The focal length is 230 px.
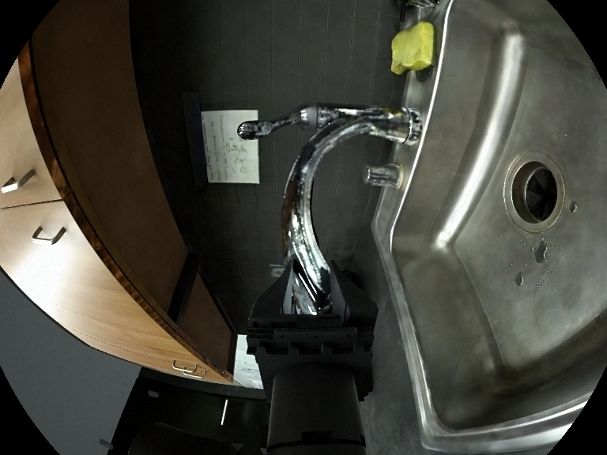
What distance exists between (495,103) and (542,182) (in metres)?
0.144

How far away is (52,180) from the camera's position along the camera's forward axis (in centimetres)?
16.2

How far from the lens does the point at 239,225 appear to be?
620 millimetres

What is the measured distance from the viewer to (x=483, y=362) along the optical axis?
0.245m

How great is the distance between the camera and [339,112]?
29.6cm

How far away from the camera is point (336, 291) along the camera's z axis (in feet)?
0.602

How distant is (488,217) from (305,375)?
37.6 cm

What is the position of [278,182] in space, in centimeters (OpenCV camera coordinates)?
(-5.9, -10.7, 53.1)

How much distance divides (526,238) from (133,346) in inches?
44.80

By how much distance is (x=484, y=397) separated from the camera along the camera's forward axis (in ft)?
0.657

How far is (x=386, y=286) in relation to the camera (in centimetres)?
44.5

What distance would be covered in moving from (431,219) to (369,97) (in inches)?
10.73

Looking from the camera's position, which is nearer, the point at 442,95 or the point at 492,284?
the point at 442,95

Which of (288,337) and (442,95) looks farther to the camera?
(442,95)

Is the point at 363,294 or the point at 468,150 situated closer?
the point at 363,294

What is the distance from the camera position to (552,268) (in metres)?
0.165

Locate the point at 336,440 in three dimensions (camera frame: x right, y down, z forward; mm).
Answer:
(16, 105, 78)
